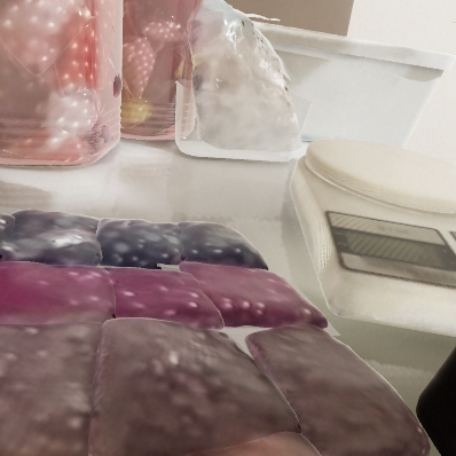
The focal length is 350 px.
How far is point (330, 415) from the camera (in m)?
0.105
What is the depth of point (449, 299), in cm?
16.0
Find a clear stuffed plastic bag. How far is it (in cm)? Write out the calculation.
Location: (230, 85)
Edge pixels: (228, 158), (259, 31)
Span in pixels = sqrt((259 - 228)^2 + (158 - 31)^2) = 131 px
Real span ≈ 14.2 cm
Depth = focal length * real span / span in pixels = 350 * 14.2 / 131 = 37.9 cm
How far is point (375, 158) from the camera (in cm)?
28.3
